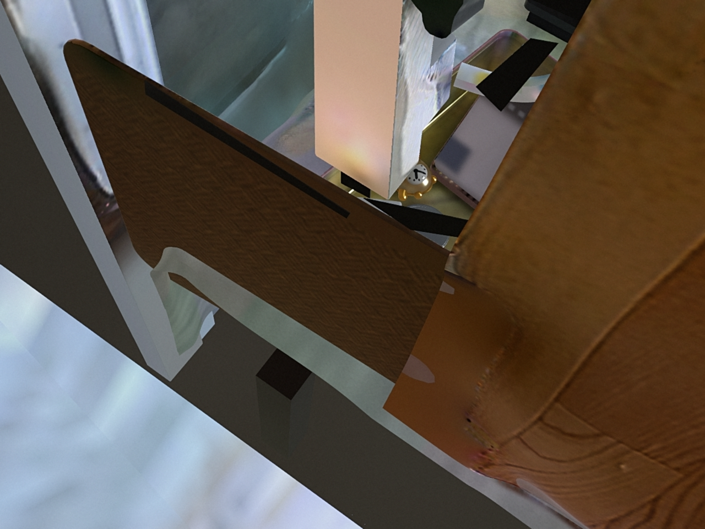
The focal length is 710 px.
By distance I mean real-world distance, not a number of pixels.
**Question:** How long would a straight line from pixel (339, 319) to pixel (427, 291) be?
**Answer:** 5.3 in

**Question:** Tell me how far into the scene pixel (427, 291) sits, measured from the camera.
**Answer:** 17.9 in

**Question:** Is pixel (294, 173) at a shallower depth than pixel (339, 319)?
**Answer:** yes

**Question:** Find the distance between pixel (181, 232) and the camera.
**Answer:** 24.4 in

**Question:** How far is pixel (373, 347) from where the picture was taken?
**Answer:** 22.8 in

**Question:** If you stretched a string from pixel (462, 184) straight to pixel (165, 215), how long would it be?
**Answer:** 11.2 in

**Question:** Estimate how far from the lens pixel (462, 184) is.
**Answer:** 27.5 in

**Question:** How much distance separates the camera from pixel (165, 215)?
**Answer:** 24.0 in

